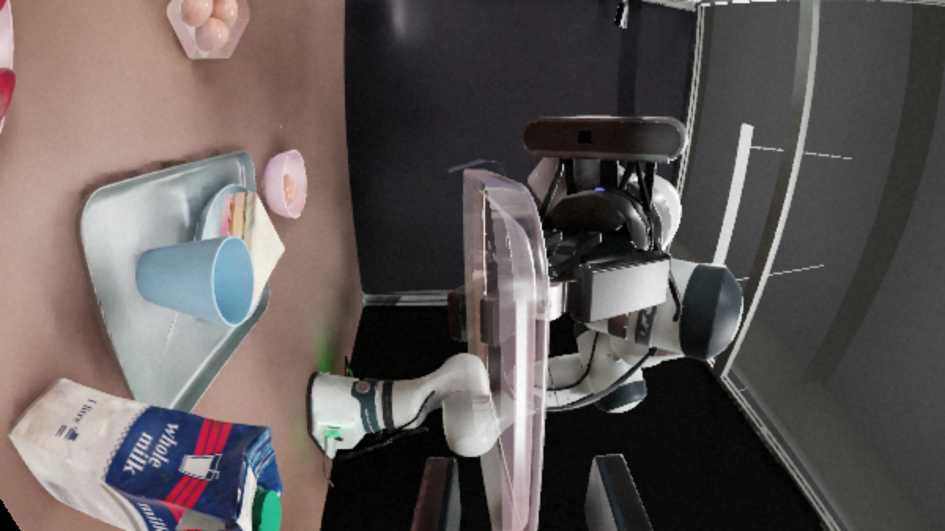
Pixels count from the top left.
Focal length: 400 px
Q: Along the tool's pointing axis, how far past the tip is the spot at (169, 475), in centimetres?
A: 3.2 centimetres
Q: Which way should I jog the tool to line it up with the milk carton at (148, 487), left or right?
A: left
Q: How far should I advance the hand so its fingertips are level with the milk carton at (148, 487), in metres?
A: 0.017 metres
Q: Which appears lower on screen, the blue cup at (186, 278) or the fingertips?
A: the fingertips
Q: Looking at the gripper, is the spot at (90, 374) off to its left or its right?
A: left
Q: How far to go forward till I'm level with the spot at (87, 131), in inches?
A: 5.1 inches
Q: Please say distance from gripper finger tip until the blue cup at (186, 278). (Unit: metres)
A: 0.318 metres
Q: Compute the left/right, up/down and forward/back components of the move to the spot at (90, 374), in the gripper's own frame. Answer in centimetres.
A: 33.7 centimetres left, 7.9 centimetres down and 8.8 centimetres forward
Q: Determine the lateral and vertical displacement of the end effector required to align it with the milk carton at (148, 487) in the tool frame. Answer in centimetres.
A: 18.4 centimetres left and 7.7 centimetres down
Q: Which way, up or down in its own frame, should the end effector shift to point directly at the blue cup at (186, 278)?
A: down
